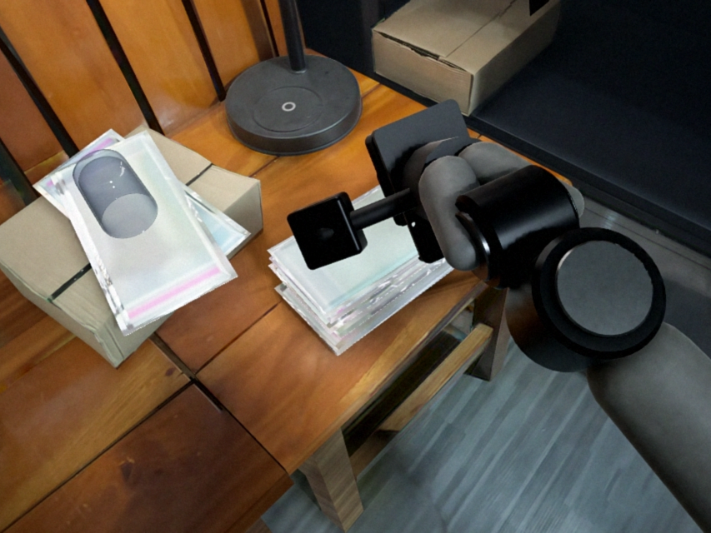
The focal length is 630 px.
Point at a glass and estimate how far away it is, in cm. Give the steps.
Pixel: (112, 177)
Edges: (88, 154), (140, 233)
Span in the image = √((140 - 88)² + (233 - 154)²) = 95 px
Actual span ≈ 7.6 cm
Depth = focal length · actual span / span in the image = 630 · 7.6 / 95 = 50.4 cm
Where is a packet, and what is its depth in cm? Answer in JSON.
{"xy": [129, 277], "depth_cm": 52.1}
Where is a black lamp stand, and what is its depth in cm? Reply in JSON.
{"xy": [257, 102], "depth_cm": 74.4}
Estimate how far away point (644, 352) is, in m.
0.287
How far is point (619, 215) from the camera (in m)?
0.725
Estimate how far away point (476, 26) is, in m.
0.782
